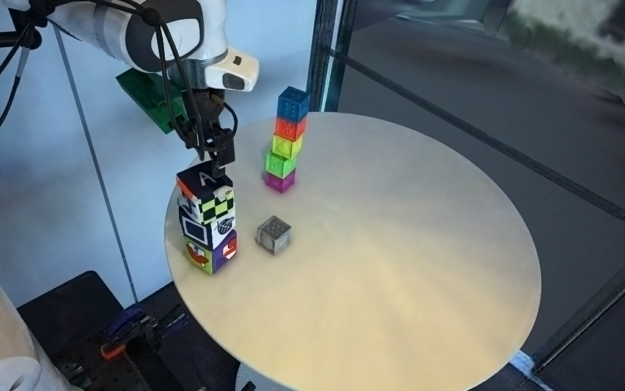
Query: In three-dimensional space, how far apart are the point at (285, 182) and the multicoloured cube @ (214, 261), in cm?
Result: ~30.9 cm
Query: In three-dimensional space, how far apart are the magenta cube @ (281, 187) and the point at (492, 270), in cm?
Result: ~54.5 cm
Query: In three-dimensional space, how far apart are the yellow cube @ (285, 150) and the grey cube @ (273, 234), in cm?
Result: ~21.2 cm
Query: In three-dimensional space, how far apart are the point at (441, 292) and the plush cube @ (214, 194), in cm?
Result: ~54.1 cm
